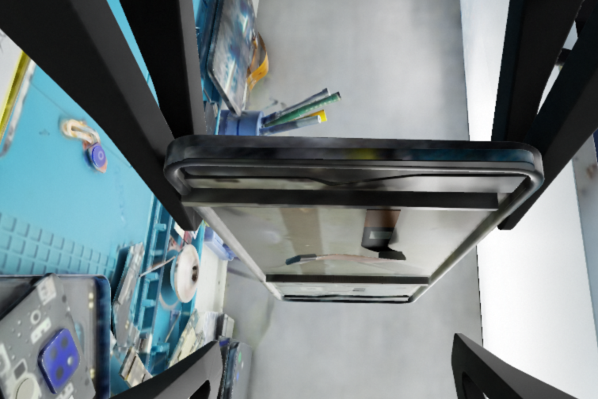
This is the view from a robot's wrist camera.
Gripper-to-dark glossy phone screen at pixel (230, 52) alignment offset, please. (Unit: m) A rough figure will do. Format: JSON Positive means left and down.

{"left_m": 0.12, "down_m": -0.10}

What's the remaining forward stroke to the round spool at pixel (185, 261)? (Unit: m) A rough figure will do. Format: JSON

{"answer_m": 0.17}

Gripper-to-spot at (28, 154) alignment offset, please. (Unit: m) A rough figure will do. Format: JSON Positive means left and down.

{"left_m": 0.15, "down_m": -0.06}

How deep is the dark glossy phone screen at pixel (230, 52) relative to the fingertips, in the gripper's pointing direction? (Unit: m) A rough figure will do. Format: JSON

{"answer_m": 0.34}

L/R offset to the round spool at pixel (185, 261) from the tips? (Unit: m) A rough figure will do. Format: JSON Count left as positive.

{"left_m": 0.12}

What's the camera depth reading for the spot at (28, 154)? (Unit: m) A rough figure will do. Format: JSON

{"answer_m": 0.20}

